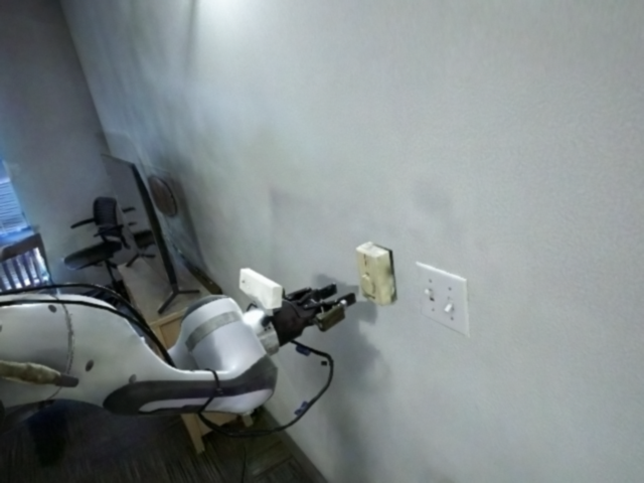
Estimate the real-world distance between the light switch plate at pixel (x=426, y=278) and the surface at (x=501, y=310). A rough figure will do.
16 cm

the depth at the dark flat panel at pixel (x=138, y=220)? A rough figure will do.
220 cm

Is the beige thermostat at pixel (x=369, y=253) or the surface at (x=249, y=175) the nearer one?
The beige thermostat at pixel (x=369, y=253)

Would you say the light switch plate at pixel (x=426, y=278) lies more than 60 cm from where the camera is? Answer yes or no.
Yes

